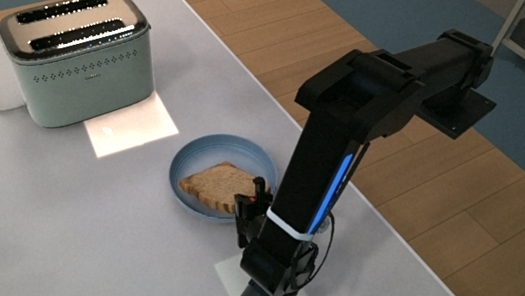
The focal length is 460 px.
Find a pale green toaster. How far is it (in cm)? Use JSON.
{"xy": [61, 52], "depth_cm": 85.4}
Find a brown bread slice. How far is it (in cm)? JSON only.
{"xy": [207, 186], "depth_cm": 82.7}
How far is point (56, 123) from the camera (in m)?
0.96
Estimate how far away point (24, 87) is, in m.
0.89
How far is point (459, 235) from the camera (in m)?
1.77
